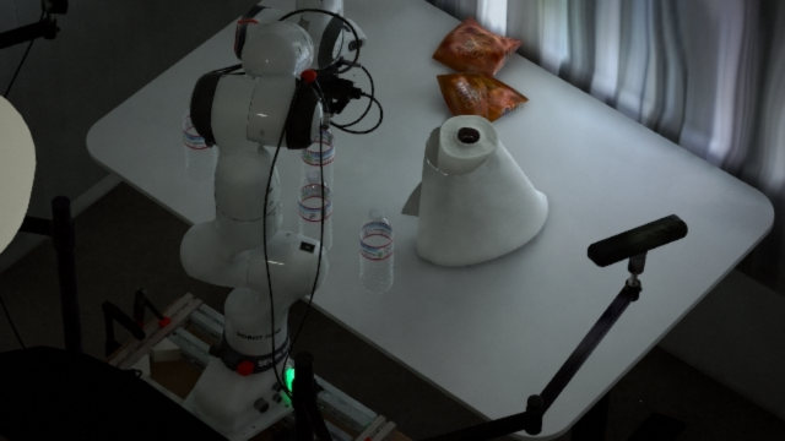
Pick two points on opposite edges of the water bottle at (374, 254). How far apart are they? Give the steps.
True size ≈ 6.3 cm
Edge pixels: (359, 254), (393, 254)
Size in pixels = 393 − 359 = 34 px
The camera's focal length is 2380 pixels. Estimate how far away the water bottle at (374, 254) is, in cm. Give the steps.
Depth = focal length × true size / size in pixels = 2380 × 6.3 / 34 = 441.0 cm
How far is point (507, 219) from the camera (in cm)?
448.4
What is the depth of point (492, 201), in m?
4.420
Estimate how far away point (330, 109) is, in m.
4.468
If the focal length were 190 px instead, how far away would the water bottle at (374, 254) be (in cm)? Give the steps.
Depth = focal length × true size / size in pixels = 190 × 6.3 / 34 = 35.2 cm
